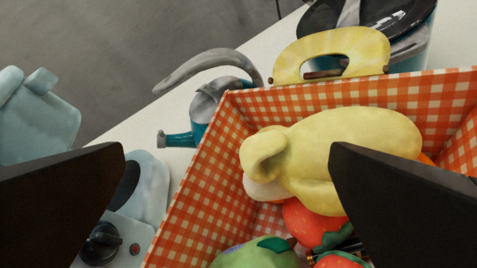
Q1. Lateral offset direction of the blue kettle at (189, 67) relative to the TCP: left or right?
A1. left

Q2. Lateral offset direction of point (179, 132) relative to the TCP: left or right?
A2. left

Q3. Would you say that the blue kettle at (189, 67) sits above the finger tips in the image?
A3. yes

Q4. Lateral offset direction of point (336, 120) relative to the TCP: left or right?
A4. right

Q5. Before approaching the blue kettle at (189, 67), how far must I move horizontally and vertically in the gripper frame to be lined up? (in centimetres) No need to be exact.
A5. left by 4; up by 2

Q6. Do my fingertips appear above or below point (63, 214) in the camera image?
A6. above

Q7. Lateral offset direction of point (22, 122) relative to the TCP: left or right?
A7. left

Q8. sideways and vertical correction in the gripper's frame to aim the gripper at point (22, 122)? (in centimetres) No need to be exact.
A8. left by 17; down by 2

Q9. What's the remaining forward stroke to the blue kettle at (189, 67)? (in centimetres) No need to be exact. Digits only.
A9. 16

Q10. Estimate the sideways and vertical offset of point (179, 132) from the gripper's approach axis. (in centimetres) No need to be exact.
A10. left by 10; down by 10

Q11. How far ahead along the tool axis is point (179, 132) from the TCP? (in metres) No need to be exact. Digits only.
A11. 0.29

